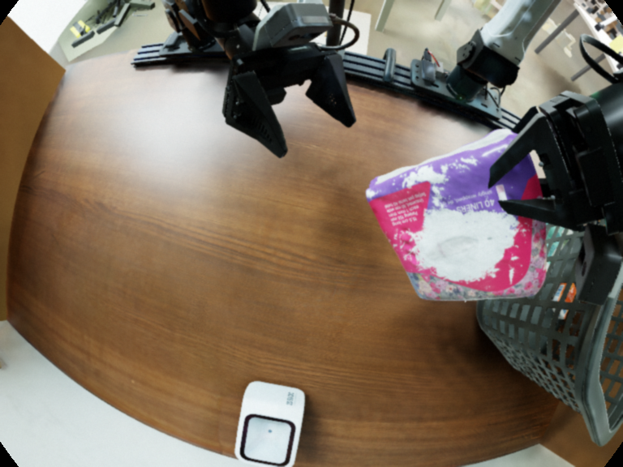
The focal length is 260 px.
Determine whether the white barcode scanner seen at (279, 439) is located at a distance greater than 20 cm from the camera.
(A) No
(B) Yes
(B)
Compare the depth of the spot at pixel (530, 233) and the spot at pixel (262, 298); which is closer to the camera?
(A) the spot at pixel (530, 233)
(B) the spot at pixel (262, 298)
(A)
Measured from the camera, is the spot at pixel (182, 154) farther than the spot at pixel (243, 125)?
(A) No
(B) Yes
(B)
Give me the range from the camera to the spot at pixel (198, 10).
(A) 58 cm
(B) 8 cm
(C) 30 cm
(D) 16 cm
(D)
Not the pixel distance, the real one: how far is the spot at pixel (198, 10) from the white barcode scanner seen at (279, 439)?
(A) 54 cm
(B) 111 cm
(A)
